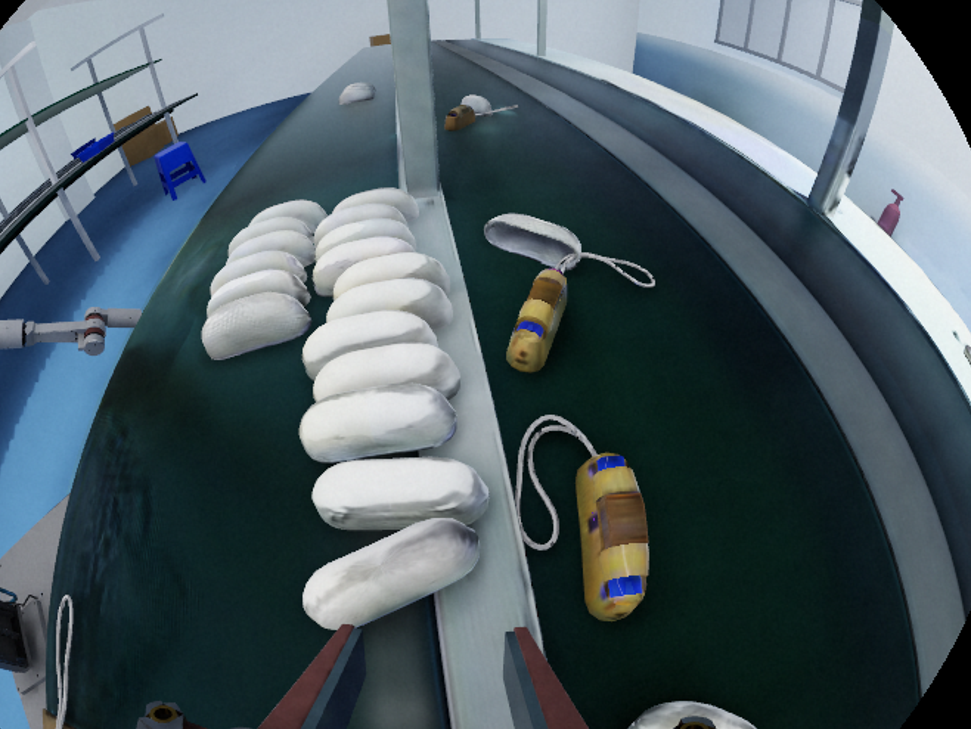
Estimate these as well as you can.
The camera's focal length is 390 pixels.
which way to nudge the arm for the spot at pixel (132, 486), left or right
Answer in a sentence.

In the photo, the spot at pixel (132, 486) is found to the left of the gripper.

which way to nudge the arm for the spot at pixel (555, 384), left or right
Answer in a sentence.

In the photo, the spot at pixel (555, 384) is found to the right of the gripper.

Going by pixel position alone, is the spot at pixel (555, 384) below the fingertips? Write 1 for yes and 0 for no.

0.

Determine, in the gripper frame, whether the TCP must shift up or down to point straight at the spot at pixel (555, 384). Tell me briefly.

The gripper should go up.

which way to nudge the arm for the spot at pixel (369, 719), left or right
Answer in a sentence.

In the photo, the spot at pixel (369, 719) is found to the left of the gripper.

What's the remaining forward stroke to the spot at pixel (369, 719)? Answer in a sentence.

Ignoring sideways offset, the spot at pixel (369, 719) is ahead of the fingertips along the gripper's pointing direction by 43 mm.

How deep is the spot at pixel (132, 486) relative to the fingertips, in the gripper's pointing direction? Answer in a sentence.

The fingertips would draw even with the spot at pixel (132, 486) after a forward move of 108 mm.

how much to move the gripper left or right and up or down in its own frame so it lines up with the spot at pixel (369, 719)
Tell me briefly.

Move the gripper 34 mm left and 72 mm down.

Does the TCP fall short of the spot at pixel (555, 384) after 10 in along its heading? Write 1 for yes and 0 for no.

0

